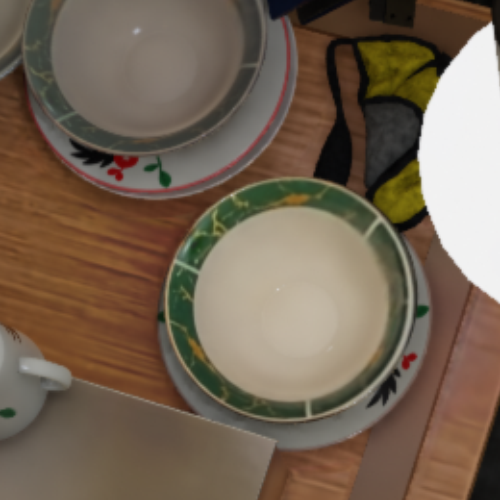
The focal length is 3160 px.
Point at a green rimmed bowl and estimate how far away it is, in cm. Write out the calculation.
Pixel: (299, 304)
Endpoints: (163, 300), (416, 300)
Apparent size = 416 − 163 = 253 px
Physical size ≈ 17.6 cm
Depth = focal length × physical size ÷ apparent size = 3160 × 17.6 ÷ 253 = 219.8 cm
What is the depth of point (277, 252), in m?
2.243
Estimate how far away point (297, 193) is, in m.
2.206
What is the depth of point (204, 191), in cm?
229.2
